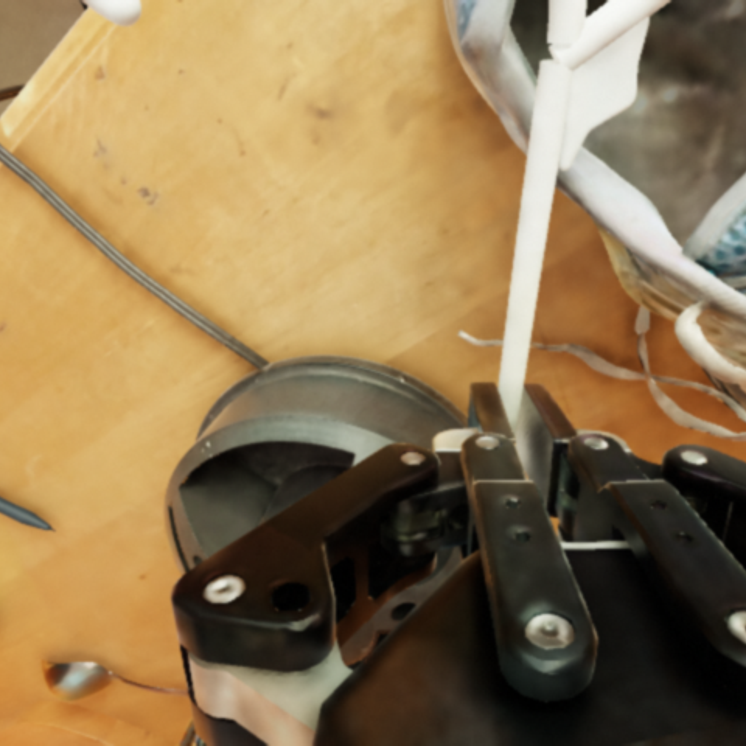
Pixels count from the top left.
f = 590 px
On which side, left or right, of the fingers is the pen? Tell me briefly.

From what I can see, left.

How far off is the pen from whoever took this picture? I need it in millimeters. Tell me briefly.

377 mm, roughly.

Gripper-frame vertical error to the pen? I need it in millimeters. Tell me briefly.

Nudge it 145 mm down.

